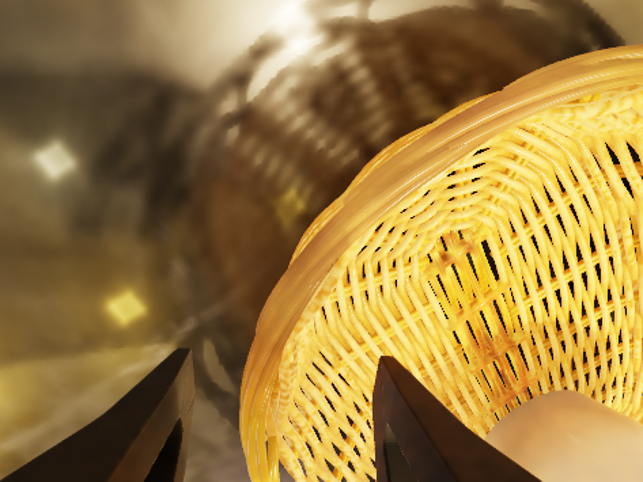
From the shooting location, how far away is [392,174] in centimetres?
8.7

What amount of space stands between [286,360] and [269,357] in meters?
0.016

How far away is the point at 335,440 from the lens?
0.160 meters

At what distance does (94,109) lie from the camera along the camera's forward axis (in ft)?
0.377

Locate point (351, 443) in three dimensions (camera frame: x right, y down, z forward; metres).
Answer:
(0.009, 0.067, 0.169)

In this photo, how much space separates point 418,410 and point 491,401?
13.1 cm

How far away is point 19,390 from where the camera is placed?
142 mm

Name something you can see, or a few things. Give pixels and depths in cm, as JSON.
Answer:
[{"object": "orange woven basket", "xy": [619, 107], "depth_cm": 10.1}]

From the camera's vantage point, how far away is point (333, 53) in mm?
126

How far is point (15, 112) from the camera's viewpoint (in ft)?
0.362

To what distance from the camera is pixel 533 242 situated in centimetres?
17.4

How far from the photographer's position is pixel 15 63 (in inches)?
4.19

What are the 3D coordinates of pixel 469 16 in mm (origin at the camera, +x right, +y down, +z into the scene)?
(33, -50, 132)
